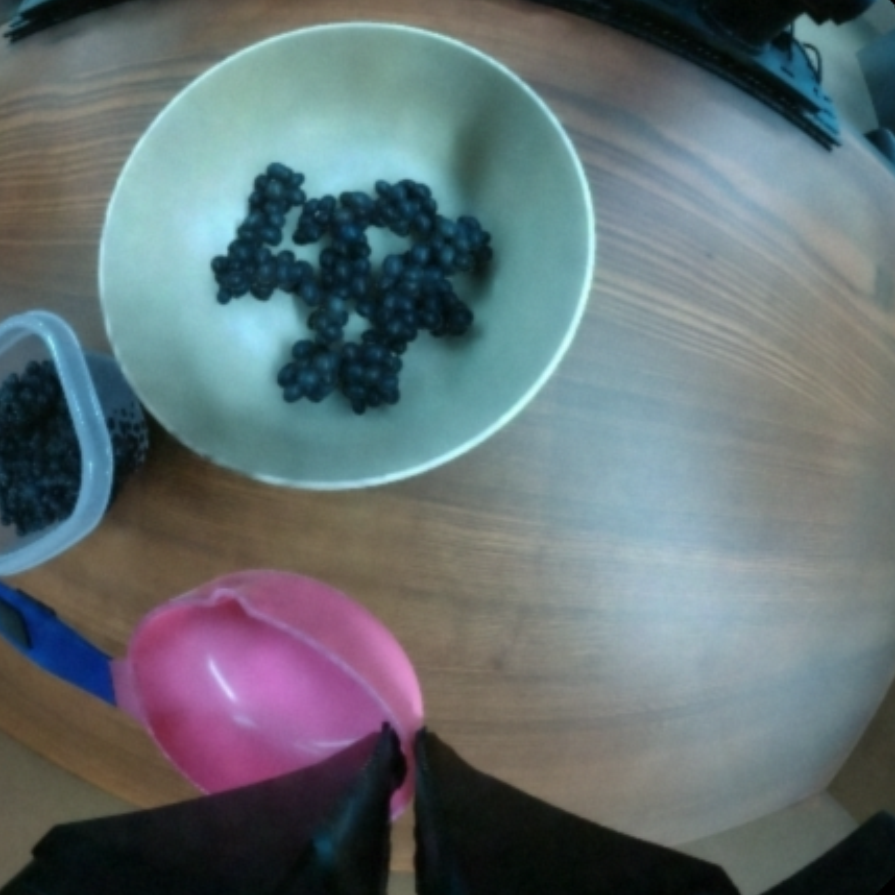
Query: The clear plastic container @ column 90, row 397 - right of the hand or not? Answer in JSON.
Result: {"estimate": false}
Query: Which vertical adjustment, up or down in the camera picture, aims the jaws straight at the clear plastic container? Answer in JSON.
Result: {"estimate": "up"}
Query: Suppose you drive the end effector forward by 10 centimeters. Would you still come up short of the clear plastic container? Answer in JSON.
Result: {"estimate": false}
